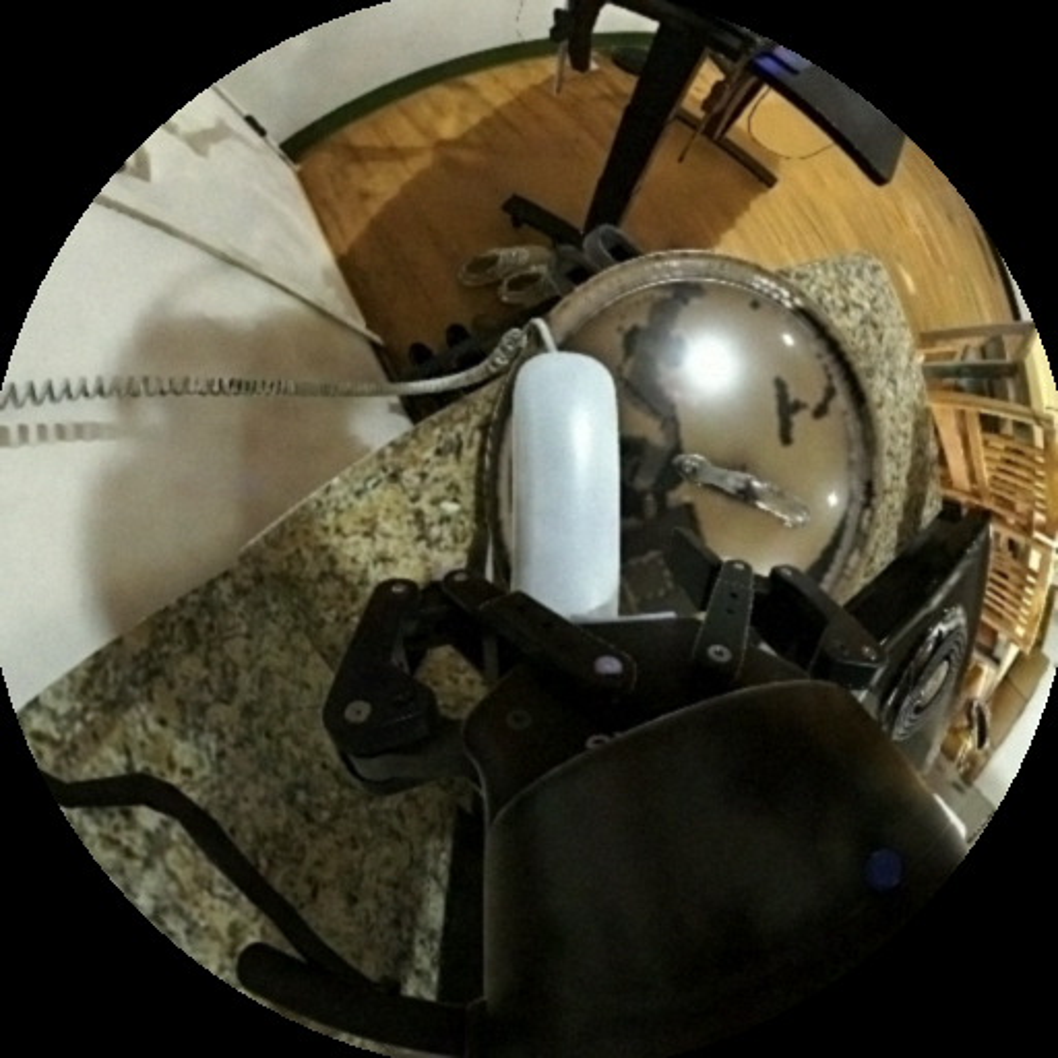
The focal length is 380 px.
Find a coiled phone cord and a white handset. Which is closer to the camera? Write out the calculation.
Coiled phone cord: pixel (304, 387), depth ≈ 28.2 cm
White handset: pixel (579, 563), depth ≈ 16.5 cm
Comparison: 16.5 < 28.2
Closer: white handset
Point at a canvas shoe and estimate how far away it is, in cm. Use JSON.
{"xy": [499, 265], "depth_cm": 85.4}
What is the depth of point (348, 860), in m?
0.148
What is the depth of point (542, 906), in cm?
2.5
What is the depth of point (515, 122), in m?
0.761
